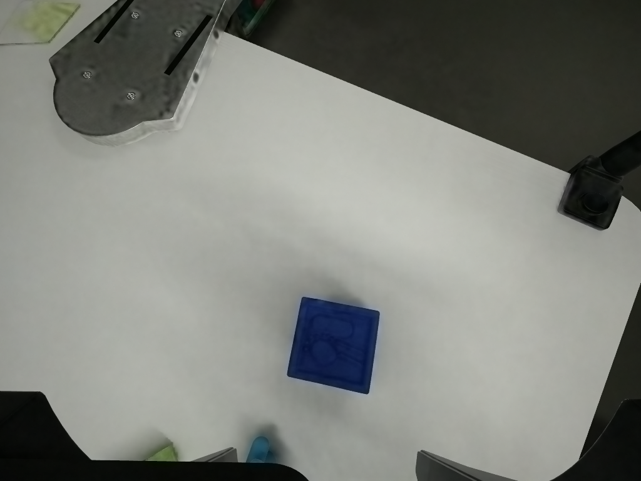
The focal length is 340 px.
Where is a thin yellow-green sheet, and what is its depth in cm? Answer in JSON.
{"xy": [34, 27], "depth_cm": 46.1}
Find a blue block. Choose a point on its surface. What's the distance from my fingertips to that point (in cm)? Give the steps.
Where the fingertips would meet: at (326, 458), depth ≈ 14.1 cm
Blue block: at (345, 361), depth ≈ 22.3 cm
Ahead = object depth - fingertip depth = 22.3 - 14.1 = 8.2 cm
Right of the fingertips ≈ 1.4 cm
Down from the fingertips ≈ -1.2 cm
Straight-line distance = sqrt(ahead^2 + right^2 + down^2) = sqrt(8.2^2 + 1.4^2 + (-1.2)^2) = 8.4 cm
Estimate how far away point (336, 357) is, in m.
0.223
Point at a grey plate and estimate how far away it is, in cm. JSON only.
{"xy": [138, 51], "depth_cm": 41.2}
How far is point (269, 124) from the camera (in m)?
0.396
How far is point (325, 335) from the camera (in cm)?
22.7
